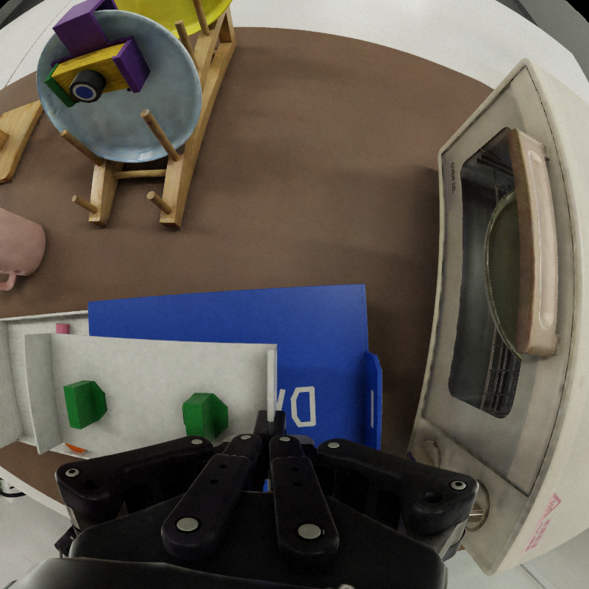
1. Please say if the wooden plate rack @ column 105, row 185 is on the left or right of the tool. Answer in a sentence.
The wooden plate rack @ column 105, row 185 is positioned to the gripper's left.
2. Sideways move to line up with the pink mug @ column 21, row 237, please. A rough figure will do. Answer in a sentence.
The off-center distance of the pink mug @ column 21, row 237 from the gripper centerline is 32 centimetres to the left.
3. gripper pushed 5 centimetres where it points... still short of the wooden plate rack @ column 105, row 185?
Yes.
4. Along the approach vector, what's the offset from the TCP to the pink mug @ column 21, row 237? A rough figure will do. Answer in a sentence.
The approach-axis offset between the TCP and the pink mug @ column 21, row 237 is 9 centimetres.
